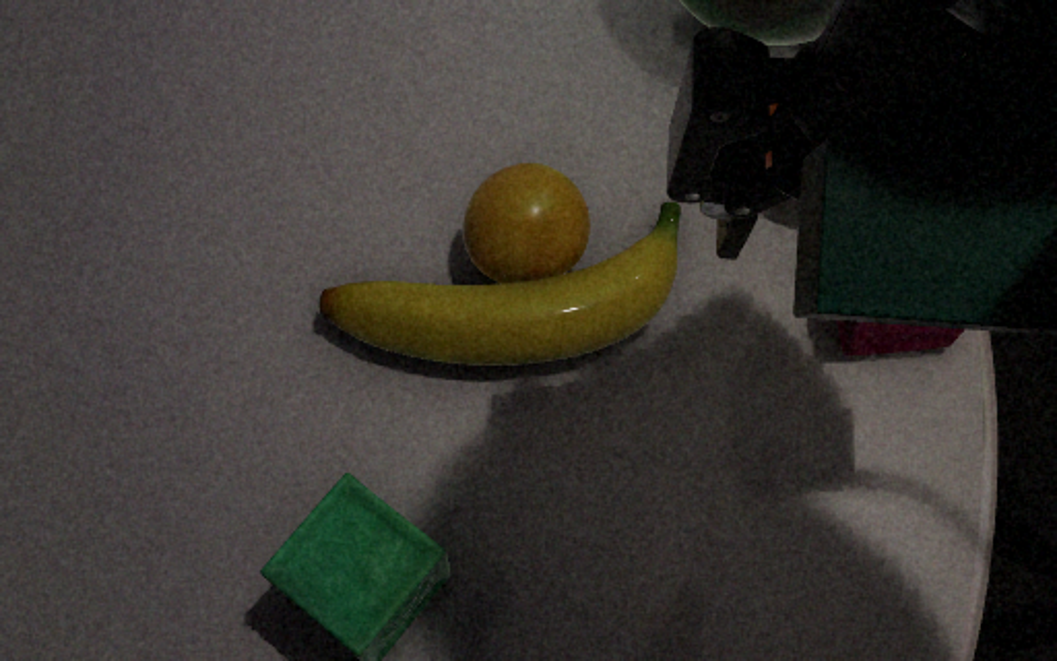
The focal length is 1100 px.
**Question:** Give your best guess for how wide the round yellow fruit at (519,242) is.
**Answer:** 6.1 cm

**Question:** what is distance of the round yellow fruit at (519,242) to the camera
**Answer:** 50.6 cm

**Question:** Need depth of the green block at (372,589) from the camera.
**Answer:** 44.2 cm

**Question:** Estimate how far from the lens the yellow banana at (624,300) is.
**Answer:** 51.4 cm

